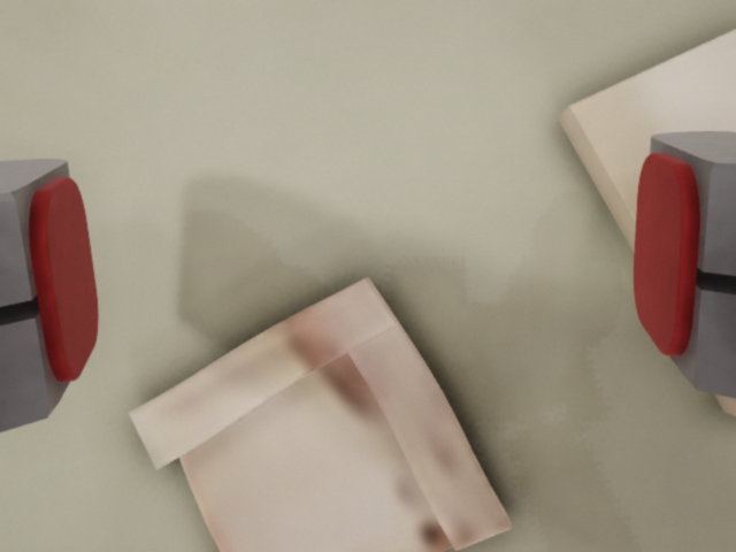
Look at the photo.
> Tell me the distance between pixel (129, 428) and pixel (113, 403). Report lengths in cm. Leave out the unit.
0.8
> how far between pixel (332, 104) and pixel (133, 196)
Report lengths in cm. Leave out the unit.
5.8
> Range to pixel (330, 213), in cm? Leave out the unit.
19.9
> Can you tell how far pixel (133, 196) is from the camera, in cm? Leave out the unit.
20.3
